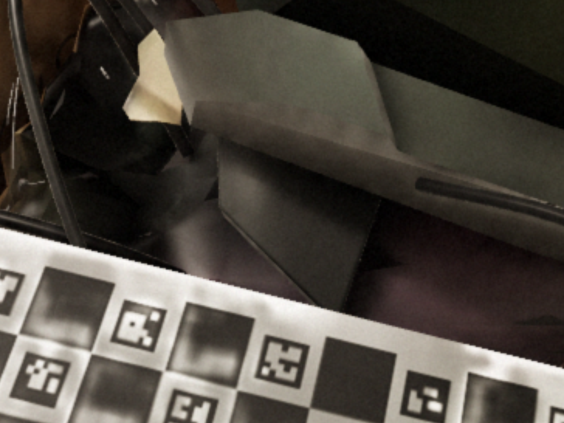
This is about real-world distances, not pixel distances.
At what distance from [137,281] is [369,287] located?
12.2cm

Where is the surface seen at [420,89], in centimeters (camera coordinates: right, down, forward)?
(3.9, -3.4, 23.2)

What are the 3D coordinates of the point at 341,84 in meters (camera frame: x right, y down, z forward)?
(0.016, -0.034, 0.220)

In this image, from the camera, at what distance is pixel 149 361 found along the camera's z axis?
8.66 inches

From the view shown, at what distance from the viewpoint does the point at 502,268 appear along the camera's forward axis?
32.6cm

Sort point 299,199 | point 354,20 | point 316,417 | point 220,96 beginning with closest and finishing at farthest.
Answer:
point 316,417 < point 220,96 < point 354,20 < point 299,199

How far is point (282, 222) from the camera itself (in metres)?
0.310

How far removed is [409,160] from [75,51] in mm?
175

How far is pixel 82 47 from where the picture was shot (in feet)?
1.147

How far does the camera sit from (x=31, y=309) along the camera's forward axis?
8.81 inches

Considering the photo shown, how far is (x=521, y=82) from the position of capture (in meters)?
0.276

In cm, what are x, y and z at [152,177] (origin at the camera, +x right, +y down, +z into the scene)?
(-5.4, -1.4, 35.0)

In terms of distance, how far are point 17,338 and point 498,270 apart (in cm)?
18.7

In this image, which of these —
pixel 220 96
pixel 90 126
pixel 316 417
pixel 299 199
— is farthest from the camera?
pixel 90 126

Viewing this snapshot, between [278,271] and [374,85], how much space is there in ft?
0.393

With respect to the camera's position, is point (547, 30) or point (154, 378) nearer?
point (154, 378)

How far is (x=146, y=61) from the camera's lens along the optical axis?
0.307 meters

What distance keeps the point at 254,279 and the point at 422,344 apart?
0.367 ft

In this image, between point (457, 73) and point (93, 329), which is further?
point (457, 73)

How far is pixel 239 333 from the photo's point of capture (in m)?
0.225

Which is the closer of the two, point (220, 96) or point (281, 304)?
point (281, 304)

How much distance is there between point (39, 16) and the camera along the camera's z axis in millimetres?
369

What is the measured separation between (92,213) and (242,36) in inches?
5.57
